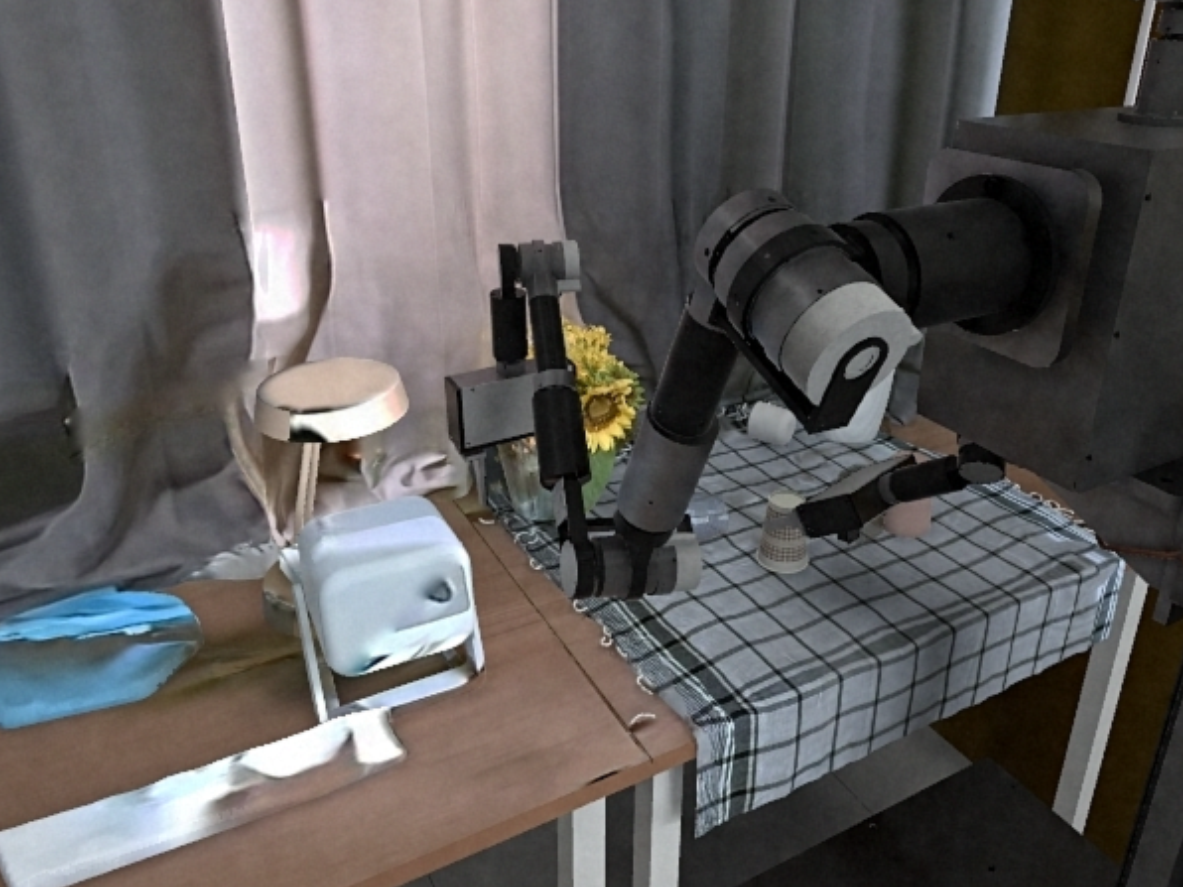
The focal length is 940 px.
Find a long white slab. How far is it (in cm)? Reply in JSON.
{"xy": [64, 834], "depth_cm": 85.4}
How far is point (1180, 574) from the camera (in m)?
0.775
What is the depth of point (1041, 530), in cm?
138.2
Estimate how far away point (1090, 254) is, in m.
0.696
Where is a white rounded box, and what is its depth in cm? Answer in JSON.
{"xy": [421, 598], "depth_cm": 98.6}
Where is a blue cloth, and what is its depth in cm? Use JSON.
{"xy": [84, 633], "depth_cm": 112.1}
